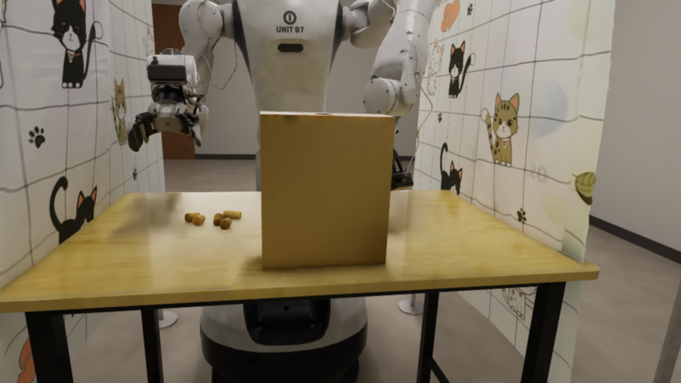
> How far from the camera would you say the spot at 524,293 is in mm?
950
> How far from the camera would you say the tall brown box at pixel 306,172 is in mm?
667
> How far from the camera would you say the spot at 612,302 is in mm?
2137
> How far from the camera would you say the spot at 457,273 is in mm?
711
